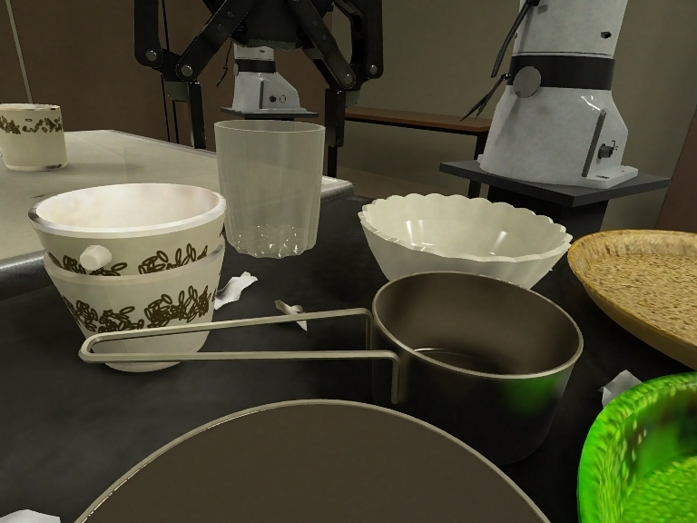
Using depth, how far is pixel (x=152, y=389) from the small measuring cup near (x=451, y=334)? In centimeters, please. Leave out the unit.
12.9
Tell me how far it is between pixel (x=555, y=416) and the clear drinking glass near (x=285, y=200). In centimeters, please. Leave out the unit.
18.7
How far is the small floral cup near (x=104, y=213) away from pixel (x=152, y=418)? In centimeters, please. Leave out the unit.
9.2
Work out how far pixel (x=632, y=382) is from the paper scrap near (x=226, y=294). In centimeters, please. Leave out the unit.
19.3
